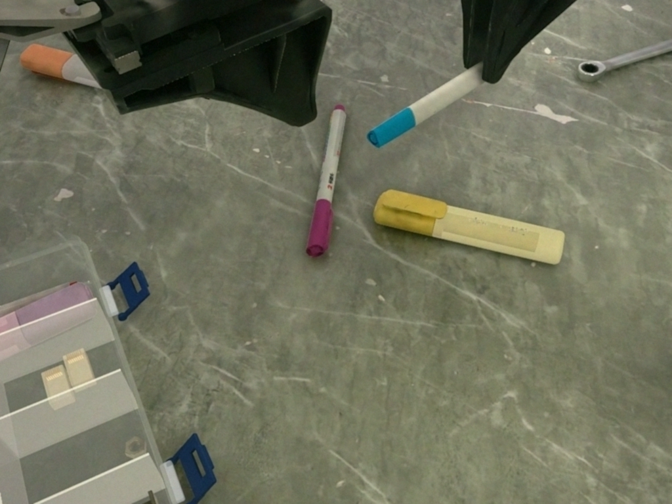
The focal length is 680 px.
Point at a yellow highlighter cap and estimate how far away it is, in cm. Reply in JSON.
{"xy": [424, 216], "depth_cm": 43.0}
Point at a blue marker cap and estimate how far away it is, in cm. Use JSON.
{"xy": [403, 117], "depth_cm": 41.3}
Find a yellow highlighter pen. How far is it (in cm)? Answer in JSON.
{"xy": [529, 242], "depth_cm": 41.6}
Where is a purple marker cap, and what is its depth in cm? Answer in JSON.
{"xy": [325, 209], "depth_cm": 43.9}
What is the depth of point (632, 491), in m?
0.332
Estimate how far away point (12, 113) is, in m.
0.523
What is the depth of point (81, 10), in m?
0.248
